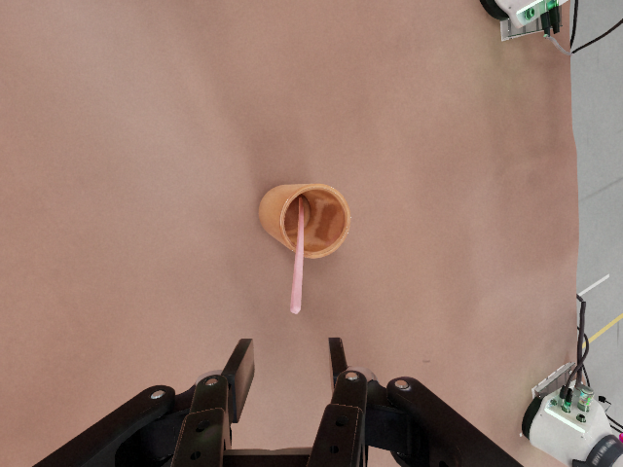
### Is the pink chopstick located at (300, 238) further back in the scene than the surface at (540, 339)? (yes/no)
no

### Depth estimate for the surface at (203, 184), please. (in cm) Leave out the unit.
36.1

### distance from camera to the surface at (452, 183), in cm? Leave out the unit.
51.3

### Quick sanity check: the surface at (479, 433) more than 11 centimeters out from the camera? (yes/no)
no

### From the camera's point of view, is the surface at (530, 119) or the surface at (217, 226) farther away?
surface at (530, 119)

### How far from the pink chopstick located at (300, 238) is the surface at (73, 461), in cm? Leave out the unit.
22.9

